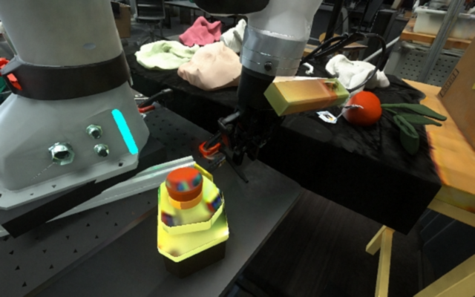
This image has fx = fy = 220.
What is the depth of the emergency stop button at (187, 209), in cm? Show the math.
Actual size ≈ 12.8 cm
Opposite edges: (181, 167), (198, 270)
Size in the image = √((198 − 181)² + (270 − 167)²) = 104 px
Depth = focal length × actual size / size in the image = 220 × 12.8 / 104 = 27.1 cm
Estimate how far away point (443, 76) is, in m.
1.166
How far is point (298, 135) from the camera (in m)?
0.475
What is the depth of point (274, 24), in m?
0.272
